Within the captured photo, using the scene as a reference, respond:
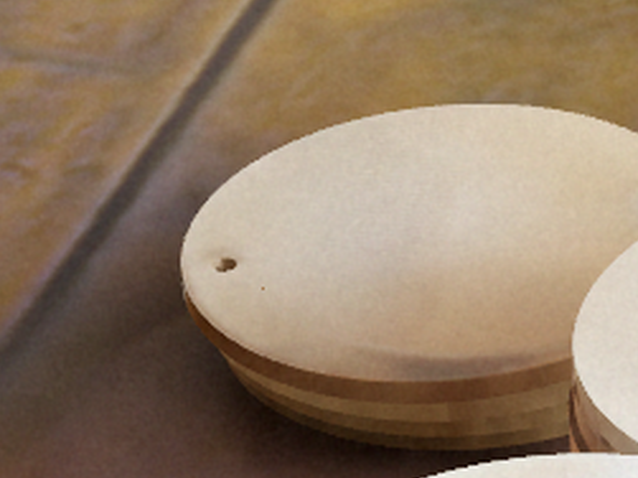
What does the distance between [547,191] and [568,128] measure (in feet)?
0.038

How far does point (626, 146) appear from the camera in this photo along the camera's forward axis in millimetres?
547

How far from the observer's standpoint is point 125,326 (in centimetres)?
54.9

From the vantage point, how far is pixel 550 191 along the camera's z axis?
0.541 meters

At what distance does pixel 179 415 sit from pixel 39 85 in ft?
0.217

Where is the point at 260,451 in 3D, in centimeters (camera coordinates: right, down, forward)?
(-0.5, 1.9, 52.8)

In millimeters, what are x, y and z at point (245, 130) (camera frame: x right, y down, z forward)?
(-7, -11, 578)

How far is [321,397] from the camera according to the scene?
1.712 feet

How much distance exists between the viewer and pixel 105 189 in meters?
0.571

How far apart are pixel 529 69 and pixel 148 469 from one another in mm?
77

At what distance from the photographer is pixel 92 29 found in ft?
1.966

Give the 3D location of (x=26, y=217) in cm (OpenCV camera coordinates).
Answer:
(-2.9, -0.2, 56.8)

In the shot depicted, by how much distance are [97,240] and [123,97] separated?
0.028 meters

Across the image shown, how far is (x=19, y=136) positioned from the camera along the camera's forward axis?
1.909 feet

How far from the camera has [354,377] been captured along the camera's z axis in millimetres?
517

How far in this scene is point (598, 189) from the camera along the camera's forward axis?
0.541m
